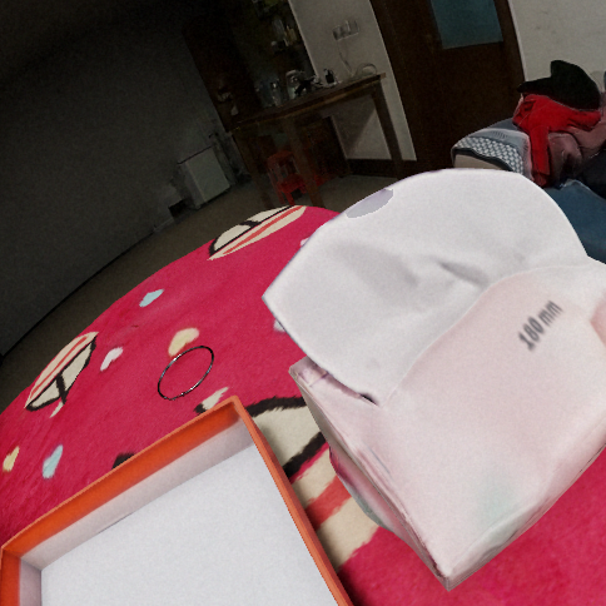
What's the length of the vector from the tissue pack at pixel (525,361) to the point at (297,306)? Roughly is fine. 6 centimeters
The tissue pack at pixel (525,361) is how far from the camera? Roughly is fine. 8 centimeters
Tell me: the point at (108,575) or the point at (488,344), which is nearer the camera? The point at (488,344)
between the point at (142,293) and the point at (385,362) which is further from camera The point at (142,293)
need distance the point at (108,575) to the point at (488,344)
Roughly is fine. 20 centimeters
